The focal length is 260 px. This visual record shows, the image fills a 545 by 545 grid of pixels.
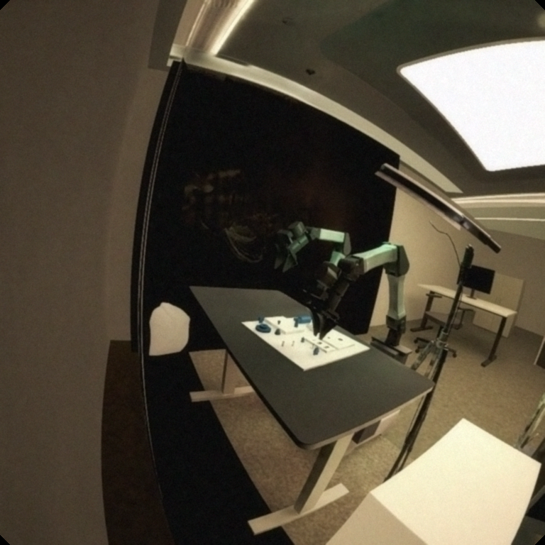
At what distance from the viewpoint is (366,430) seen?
41.29 inches

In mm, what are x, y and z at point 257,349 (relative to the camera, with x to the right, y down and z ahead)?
(-51, 260, 853)

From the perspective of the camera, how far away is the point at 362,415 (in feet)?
1.839

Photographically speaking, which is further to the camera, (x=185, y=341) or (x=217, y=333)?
(x=185, y=341)

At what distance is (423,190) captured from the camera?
2.689ft

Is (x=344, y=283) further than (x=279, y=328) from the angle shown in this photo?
No

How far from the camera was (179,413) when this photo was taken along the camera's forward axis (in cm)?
134.2

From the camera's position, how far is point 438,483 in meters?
0.453

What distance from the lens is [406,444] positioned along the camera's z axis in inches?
30.90

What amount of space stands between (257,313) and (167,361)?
3.712 feet

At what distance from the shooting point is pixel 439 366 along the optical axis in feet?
2.592

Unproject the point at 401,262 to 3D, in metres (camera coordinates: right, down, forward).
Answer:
(0.480, -0.036, 0.891)

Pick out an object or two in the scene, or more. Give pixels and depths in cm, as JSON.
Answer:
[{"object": "off-white cloth", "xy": [169, 328], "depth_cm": 191.9}]

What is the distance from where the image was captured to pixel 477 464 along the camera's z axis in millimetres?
490

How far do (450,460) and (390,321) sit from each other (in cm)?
62.9

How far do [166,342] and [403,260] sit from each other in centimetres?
180.0

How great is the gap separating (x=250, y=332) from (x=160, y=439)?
835 millimetres

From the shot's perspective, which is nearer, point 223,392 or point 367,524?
point 367,524
